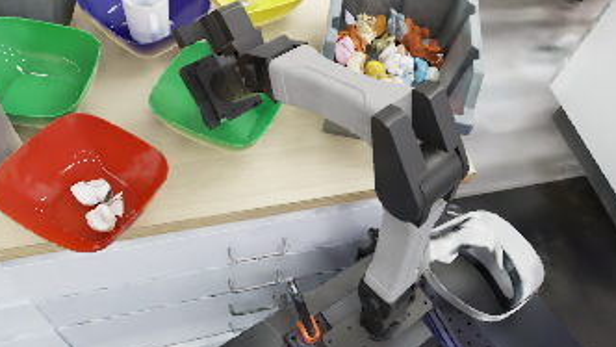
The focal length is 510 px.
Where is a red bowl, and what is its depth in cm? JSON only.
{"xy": [95, 140], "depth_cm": 79.4}
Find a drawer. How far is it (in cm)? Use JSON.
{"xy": [359, 216], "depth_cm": 96.5}
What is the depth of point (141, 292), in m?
0.971
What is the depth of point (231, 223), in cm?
86.9
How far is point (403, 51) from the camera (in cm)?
104.1
